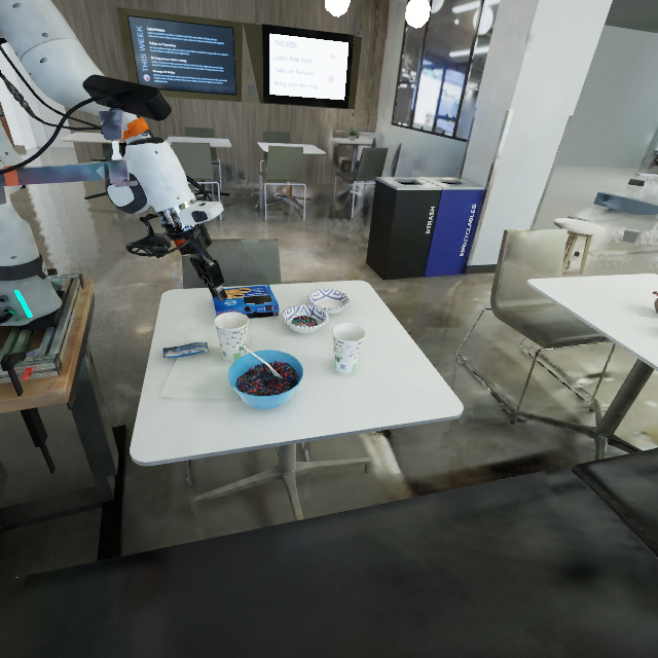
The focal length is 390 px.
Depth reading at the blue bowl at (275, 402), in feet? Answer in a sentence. The image puts the blue bowl at (275, 402) at a depth of 2.9 feet.
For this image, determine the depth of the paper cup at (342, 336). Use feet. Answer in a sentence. Looking through the camera, the paper cup at (342, 336) is about 3.5 feet away.
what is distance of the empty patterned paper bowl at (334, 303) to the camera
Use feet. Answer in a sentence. The distance between the lens and the empty patterned paper bowl at (334, 303) is 4.5 feet.
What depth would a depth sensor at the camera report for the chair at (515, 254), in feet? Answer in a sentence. The camera sees the chair at (515, 254) at a depth of 6.9 feet.
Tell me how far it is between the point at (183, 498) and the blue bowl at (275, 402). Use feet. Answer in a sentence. The distance of the point at (183, 498) from the blue bowl at (275, 402) is about 3.0 feet.
